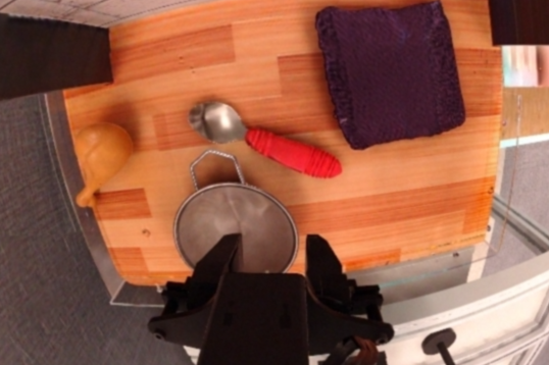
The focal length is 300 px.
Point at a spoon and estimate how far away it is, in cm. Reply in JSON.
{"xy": [288, 154], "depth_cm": 21.6}
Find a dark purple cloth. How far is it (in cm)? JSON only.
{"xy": [397, 67], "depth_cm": 20.2}
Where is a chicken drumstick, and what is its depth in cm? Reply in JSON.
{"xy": [93, 145], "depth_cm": 18.2}
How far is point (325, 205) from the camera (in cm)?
24.7
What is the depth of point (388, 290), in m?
0.548
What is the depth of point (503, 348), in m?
0.373
